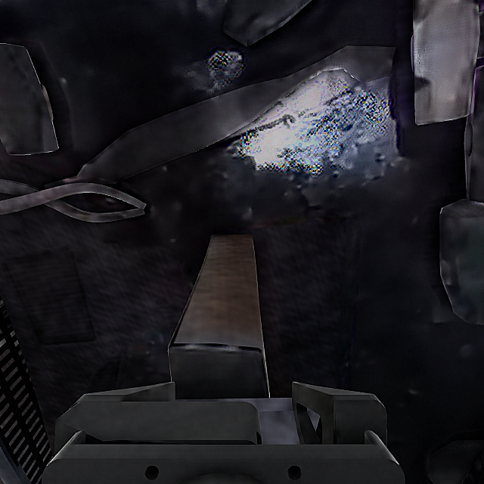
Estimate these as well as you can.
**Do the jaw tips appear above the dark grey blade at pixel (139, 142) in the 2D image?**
No.

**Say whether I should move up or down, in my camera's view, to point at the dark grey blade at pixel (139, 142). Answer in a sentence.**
To face the dark grey blade head-on, the arm should shift in its camera frame up.

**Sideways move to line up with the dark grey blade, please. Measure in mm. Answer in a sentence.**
In the left-right direction, the dark grey blade is displaced from the claw by 126 mm left.

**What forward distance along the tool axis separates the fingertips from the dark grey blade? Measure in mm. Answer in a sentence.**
Along the tool axis, the dark grey blade sits beyond the tool tip by 188 mm.

